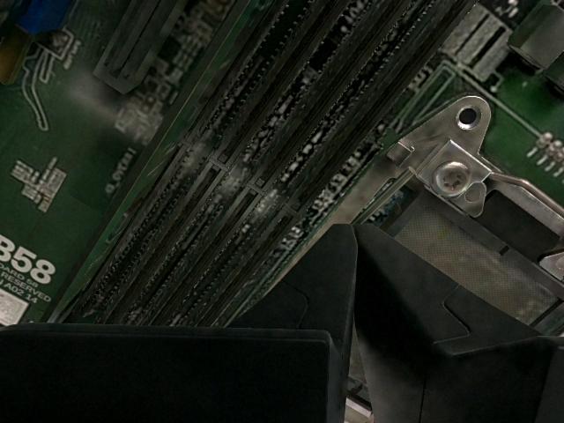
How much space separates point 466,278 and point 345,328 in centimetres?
7.8

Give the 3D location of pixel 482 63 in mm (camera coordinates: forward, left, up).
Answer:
(112, -43, 32)

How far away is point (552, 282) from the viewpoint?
5.06 inches

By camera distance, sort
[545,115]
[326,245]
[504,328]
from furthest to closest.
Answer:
[545,115] > [326,245] > [504,328]

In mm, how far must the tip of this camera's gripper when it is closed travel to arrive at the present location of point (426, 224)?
25

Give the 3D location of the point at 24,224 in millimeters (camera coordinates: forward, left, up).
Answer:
(134, 67, -3)

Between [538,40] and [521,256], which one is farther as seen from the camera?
[521,256]

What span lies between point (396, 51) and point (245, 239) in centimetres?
5.8

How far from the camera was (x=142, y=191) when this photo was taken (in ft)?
0.37

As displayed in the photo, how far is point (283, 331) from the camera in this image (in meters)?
0.04

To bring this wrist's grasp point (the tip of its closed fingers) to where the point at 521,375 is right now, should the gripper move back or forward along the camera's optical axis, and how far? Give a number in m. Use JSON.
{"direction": "back", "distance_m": 0.072}

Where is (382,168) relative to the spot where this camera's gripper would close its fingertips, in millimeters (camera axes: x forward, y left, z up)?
(10, -9, 18)

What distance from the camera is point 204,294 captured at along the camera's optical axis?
14.1 cm

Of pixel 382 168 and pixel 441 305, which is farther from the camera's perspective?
pixel 382 168

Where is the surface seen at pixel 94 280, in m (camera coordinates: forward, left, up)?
(0.134, 0.048, -0.018)

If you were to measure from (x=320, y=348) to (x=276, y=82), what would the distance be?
0.09 m

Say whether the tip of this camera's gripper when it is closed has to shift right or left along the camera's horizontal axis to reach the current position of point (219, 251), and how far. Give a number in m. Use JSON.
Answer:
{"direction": "left", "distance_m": 0.030}

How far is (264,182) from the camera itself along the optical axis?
12.0cm

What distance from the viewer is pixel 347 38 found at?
0.11 m

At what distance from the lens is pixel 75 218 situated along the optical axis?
13.3 centimetres

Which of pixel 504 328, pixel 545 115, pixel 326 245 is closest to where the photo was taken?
pixel 504 328

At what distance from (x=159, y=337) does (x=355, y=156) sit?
9.2 centimetres

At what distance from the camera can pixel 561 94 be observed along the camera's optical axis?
114 mm

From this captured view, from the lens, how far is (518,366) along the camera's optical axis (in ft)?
0.13

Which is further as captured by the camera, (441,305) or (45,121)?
(45,121)

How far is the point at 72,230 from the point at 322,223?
0.213 ft

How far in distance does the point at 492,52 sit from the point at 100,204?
99mm
